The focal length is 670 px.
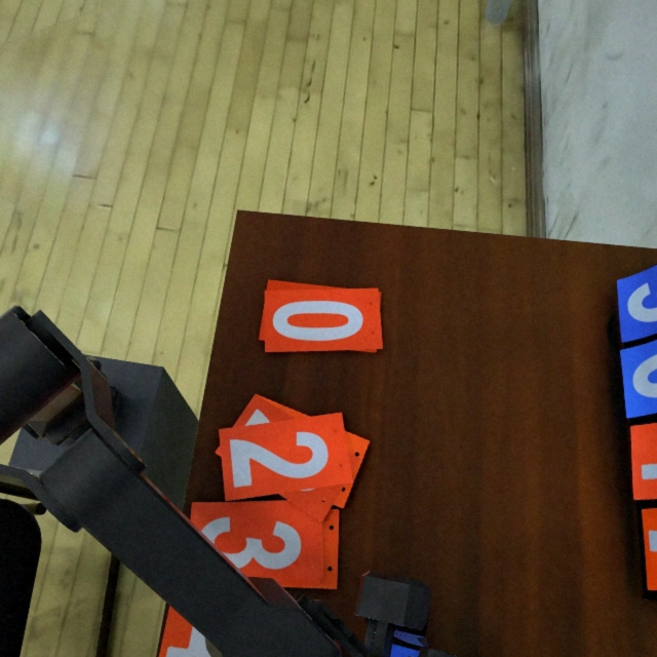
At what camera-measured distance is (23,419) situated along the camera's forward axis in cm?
38.5

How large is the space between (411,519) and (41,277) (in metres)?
1.29

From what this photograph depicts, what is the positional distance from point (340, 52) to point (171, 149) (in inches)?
22.75

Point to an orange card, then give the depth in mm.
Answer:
[267, 456], 735 mm

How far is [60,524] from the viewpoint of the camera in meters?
1.44

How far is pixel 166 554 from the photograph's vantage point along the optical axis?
37.5cm

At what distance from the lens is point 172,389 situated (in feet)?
2.76

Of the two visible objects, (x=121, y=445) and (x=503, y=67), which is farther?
(x=503, y=67)

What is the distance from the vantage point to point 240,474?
727 mm

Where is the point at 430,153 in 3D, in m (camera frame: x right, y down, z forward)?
(0.278, -0.476, 1.821)

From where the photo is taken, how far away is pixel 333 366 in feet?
2.58

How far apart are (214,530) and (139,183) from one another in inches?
50.87

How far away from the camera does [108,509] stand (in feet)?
1.17

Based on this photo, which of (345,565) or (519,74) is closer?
(345,565)

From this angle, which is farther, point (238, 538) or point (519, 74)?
point (519, 74)

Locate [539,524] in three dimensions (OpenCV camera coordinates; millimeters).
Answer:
(226, 210, 718)

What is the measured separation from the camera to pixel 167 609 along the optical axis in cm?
68.2

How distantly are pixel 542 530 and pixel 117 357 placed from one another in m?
1.15
